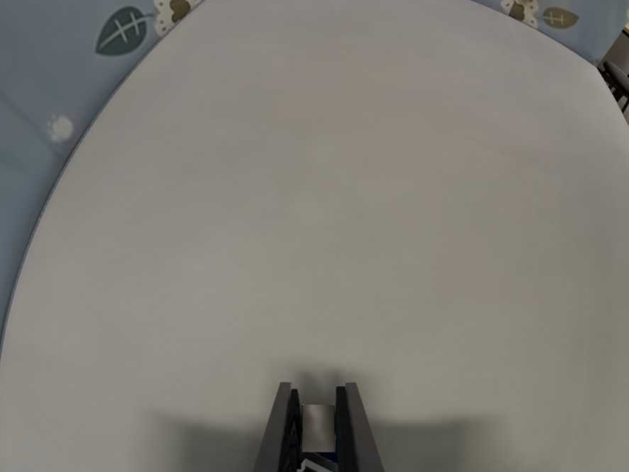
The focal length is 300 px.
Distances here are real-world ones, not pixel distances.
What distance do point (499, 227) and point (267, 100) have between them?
0.182 meters

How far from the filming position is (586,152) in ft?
0.652

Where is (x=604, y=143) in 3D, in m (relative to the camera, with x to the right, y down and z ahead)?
(0.330, -0.111, 0.209)

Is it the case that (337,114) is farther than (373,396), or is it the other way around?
(337,114)

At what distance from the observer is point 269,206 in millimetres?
166

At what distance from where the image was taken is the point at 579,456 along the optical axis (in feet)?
0.335

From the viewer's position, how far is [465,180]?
0.578 feet

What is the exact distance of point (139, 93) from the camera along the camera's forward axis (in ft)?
0.684

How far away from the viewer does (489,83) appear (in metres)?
0.221

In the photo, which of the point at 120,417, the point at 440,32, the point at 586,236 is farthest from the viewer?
the point at 440,32

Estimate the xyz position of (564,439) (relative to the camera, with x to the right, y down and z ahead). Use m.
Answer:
(0.164, 0.131, 0.110)

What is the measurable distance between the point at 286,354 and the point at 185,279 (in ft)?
0.223

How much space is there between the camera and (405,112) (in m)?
0.197

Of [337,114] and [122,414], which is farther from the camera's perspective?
[337,114]

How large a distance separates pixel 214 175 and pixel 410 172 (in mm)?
122

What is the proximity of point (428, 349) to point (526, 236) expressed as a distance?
0.104 meters

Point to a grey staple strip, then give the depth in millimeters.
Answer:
[313, 438], 86 millimeters

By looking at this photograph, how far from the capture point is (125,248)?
15.5 centimetres
